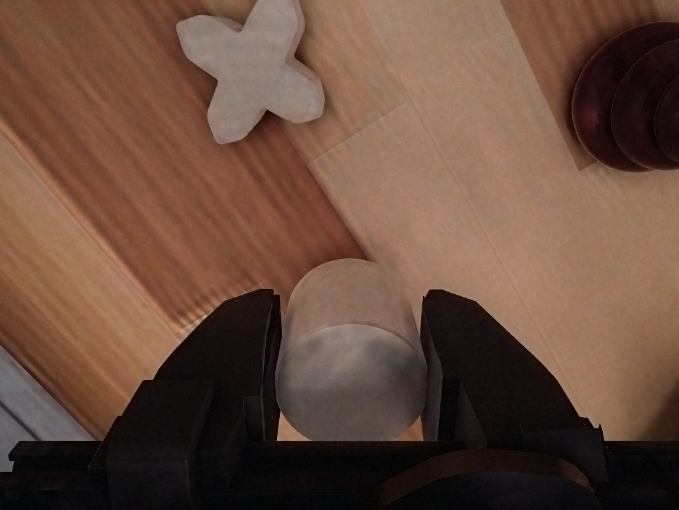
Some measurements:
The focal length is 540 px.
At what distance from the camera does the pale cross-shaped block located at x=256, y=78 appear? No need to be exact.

About 11 cm from the camera.

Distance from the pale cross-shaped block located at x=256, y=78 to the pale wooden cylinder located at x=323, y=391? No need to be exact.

About 6 cm apart.

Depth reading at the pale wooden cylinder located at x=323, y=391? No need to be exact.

10 cm or so.

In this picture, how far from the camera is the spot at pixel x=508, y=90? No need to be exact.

I'd say 14 cm.

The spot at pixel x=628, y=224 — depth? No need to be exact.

15 cm.

